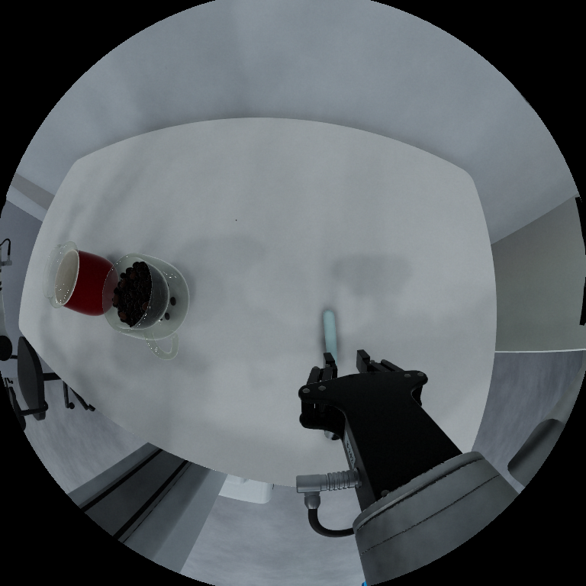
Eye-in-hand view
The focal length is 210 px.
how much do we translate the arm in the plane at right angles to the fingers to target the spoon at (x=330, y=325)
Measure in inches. left 0.3, up 1.0
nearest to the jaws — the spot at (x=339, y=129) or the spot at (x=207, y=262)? spot at (x=207, y=262)
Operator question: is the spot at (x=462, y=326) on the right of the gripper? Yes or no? Yes
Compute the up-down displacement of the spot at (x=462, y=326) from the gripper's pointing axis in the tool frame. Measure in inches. up 0.4
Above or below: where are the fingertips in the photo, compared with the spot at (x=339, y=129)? Below
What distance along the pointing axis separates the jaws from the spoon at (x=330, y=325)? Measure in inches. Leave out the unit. 1.6
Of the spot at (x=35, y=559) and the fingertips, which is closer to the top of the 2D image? The fingertips
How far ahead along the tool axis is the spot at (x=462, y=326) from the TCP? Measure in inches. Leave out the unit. 1.8
